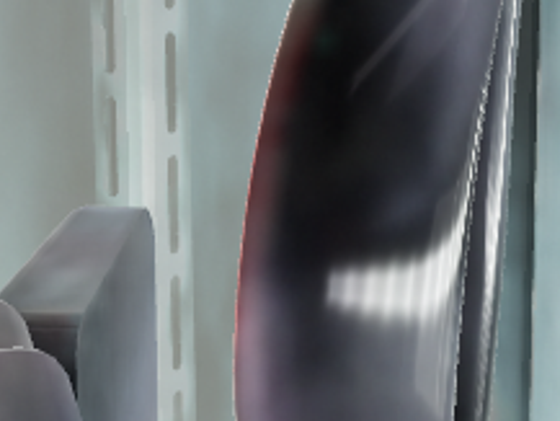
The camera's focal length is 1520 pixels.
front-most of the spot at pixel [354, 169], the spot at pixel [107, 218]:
the spot at pixel [107, 218]
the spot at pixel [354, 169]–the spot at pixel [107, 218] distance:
3.1 cm
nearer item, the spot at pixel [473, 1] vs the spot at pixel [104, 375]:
the spot at pixel [104, 375]
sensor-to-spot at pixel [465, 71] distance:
14.5 cm
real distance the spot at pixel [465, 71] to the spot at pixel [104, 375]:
5.7 cm
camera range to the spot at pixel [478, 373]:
16.5 cm
